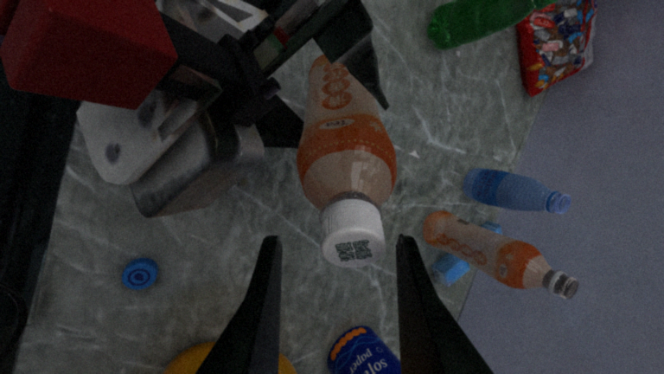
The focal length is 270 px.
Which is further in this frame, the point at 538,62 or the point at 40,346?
the point at 538,62

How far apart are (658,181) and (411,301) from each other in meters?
0.602

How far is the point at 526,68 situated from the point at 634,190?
274 millimetres

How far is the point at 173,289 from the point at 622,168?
0.739 m

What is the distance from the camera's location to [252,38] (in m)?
0.076

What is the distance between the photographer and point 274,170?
0.350 metres

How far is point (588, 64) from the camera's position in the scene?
522 millimetres

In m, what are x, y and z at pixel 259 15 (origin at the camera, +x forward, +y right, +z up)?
(0.102, -0.027, 0.065)

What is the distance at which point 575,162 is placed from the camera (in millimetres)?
531

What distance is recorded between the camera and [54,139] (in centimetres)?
24.7

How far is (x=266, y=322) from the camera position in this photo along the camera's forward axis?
9.4cm

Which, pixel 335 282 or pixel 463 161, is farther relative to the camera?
pixel 463 161

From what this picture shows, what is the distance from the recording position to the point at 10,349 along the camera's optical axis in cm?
23.7

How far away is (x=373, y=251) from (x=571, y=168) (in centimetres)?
61.9

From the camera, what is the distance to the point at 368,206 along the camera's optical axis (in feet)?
0.413

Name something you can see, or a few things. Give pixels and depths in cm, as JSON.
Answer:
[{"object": "blue bottle cap", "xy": [135, 274], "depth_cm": 29.5}, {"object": "small blue bottle", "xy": [479, 187], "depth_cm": 47.6}, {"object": "blue block", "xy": [449, 275], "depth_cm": 50.5}]

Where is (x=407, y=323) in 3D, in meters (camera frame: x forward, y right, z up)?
(0.103, 0.029, -0.052)

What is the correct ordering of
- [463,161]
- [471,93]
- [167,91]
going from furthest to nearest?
[463,161], [471,93], [167,91]
